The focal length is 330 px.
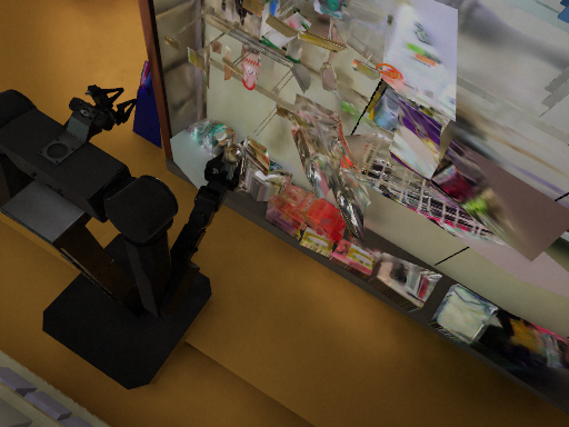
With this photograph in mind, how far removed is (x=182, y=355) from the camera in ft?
5.88

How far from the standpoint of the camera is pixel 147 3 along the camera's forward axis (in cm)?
128.6

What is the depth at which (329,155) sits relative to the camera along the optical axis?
4.908 ft

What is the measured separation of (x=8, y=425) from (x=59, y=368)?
0.70m

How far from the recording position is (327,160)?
1.53 metres

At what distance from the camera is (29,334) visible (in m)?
1.70

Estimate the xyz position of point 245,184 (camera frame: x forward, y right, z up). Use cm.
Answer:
(220.6, -26.4, 19.7)

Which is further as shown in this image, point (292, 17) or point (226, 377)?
point (226, 377)

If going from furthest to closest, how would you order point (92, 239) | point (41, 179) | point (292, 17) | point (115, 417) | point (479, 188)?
point (115, 417)
point (479, 188)
point (292, 17)
point (92, 239)
point (41, 179)

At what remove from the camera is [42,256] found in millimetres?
1878

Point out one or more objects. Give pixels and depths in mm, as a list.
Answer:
- dark goods (498,340): 1935 mm

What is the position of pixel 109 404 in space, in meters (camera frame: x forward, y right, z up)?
(1.633, -0.868, -0.946)

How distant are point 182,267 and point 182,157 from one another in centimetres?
120.1

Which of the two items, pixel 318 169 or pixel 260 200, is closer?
pixel 318 169

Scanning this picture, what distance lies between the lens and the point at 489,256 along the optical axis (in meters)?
1.39

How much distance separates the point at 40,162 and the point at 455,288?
2.20 metres

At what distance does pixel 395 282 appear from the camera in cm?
196.1

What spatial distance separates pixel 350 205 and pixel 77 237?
120.3 centimetres
